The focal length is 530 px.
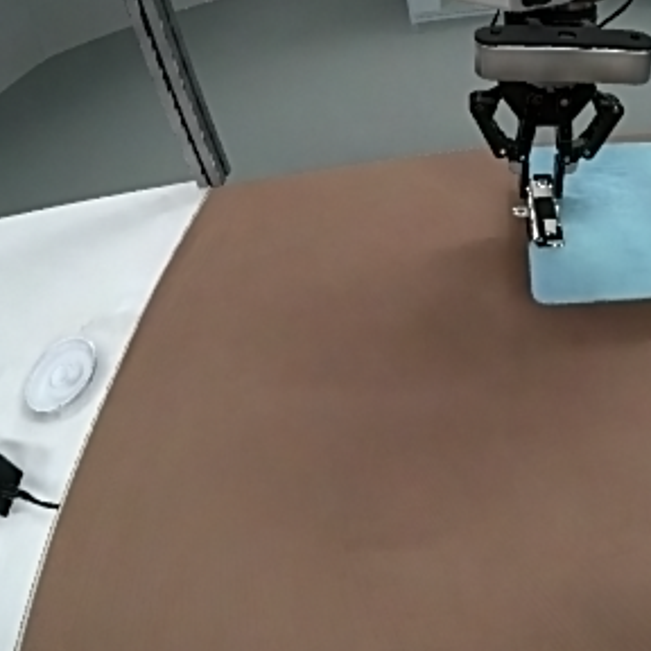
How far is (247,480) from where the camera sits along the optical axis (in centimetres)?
38.9

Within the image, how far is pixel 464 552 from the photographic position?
308mm

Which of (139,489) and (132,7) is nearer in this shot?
(139,489)

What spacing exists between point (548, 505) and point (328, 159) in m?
1.996

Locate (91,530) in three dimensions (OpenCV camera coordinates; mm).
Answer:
(-197, 173, 390)

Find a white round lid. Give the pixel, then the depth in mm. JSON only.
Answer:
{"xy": [71, 356], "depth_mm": 543}

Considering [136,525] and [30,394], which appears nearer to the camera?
[136,525]

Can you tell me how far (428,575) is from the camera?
12.02 inches

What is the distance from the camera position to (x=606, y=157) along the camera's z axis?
0.460m

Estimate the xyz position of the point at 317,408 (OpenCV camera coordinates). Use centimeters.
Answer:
(-0.7, 6.6, 41.6)

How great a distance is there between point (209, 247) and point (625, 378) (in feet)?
1.515

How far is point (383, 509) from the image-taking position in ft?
1.131

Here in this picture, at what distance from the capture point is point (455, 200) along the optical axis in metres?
0.543

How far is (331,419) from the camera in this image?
0.406 metres

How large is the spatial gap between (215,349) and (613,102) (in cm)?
41.7

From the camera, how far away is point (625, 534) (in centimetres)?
27.7

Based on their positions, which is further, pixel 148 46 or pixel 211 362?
pixel 148 46

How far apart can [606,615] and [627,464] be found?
0.106 meters
